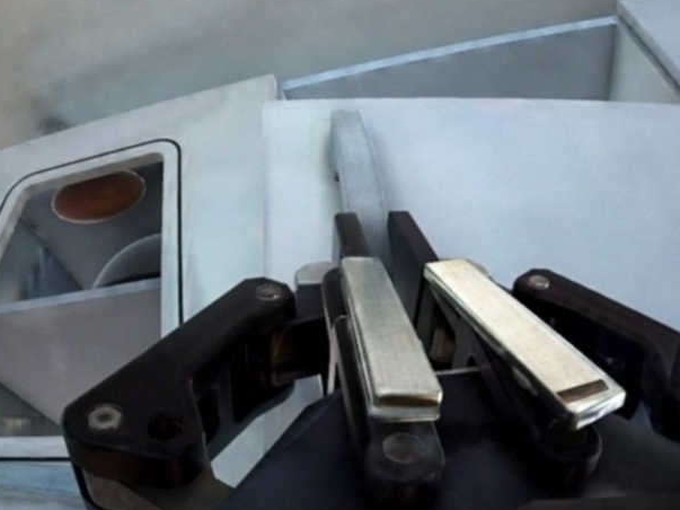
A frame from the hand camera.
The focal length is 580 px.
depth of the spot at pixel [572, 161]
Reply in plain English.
Somewhere near 24.2 centimetres.
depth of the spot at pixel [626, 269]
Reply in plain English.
Somewhere near 20.6 centimetres.
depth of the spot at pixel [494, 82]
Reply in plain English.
Somewhere near 38.3 centimetres.
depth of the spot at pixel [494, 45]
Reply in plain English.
Somewhere near 35.9 centimetres.
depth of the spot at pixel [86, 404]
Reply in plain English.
Somewhere near 8.6 centimetres.
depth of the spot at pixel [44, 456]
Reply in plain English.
Somewhere near 23.0 centimetres.
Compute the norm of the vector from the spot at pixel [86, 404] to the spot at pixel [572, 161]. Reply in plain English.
Just about 22.1 centimetres.
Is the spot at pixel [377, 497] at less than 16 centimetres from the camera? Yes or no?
Yes
